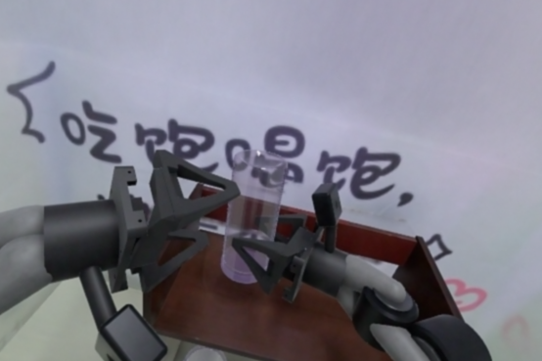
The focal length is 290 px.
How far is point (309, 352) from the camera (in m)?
0.39
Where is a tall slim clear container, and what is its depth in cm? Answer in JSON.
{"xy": [246, 209], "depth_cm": 36.3}
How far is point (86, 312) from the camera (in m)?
0.64
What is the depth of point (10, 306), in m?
0.19
